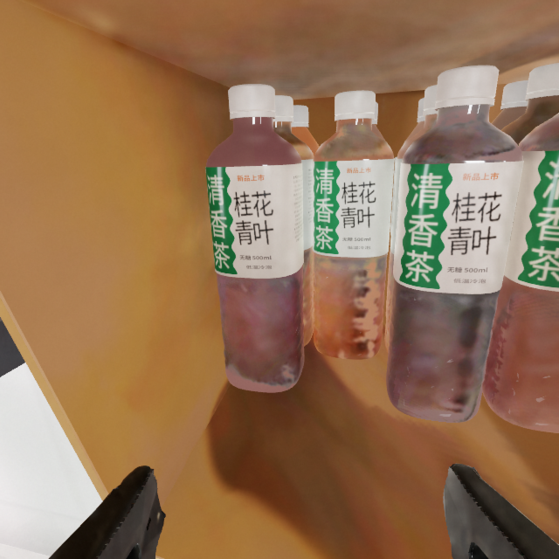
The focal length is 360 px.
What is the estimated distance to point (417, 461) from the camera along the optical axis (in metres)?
0.214

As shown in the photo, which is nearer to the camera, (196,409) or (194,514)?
(194,514)

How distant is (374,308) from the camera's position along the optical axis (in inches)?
11.13

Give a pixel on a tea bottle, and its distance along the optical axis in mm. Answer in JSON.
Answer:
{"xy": [272, 286], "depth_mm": 232}

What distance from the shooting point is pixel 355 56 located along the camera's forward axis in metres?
0.200

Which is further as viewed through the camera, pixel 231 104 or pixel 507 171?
pixel 231 104

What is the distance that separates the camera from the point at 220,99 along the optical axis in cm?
26.5

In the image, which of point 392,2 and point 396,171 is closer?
point 392,2

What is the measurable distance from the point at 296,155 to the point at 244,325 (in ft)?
0.378

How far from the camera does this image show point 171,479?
20.6 cm

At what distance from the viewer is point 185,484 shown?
0.209 meters

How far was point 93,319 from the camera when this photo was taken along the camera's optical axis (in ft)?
0.490

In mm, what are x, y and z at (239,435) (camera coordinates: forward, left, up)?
(243, 27, -105)

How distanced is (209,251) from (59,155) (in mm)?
132

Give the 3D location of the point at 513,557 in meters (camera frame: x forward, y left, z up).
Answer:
(0.060, -0.039, -0.046)

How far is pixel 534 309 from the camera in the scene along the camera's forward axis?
193mm

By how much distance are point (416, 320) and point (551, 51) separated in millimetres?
168

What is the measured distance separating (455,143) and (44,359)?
201 mm
